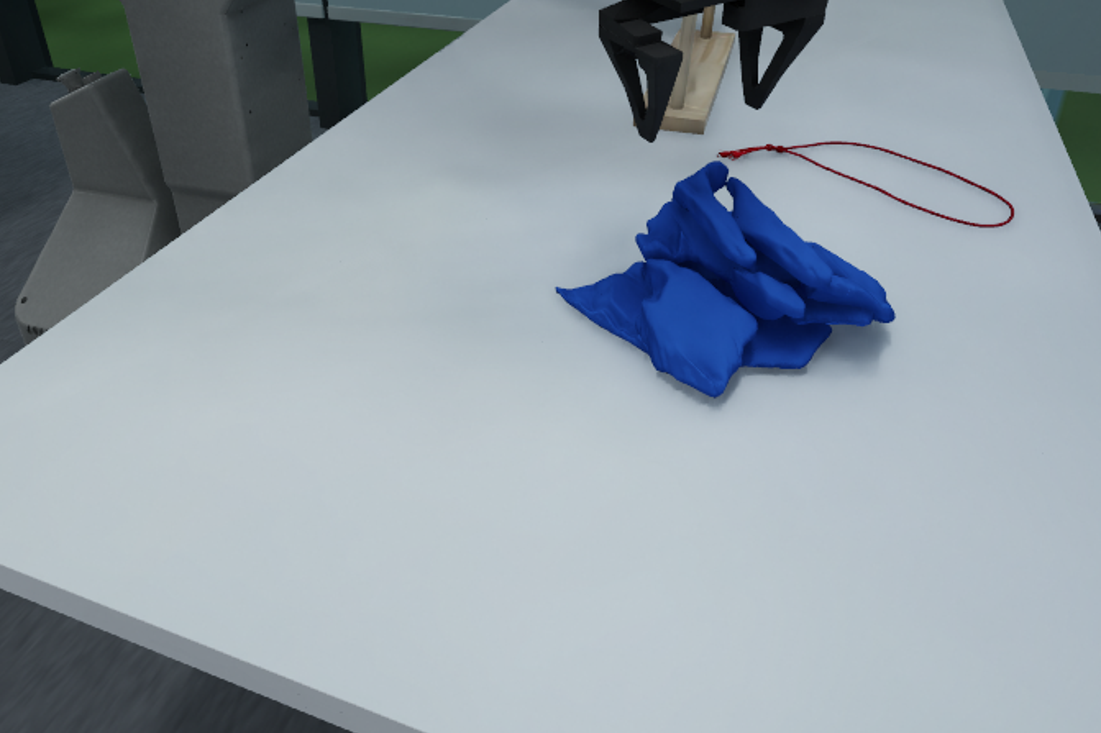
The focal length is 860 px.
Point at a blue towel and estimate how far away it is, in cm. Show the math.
Position in the image: (747, 300)
Opposite edges: (670, 375), (784, 224)
Span in the image = √((784 − 670)² + (375 − 224)²) = 189 px
True span ≈ 13.5 cm
Distance = focal length × true span / span in the image = 860 × 13.5 / 189 = 61.4 cm
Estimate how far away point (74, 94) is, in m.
1.303
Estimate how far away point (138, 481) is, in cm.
51.4
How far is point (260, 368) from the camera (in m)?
0.605
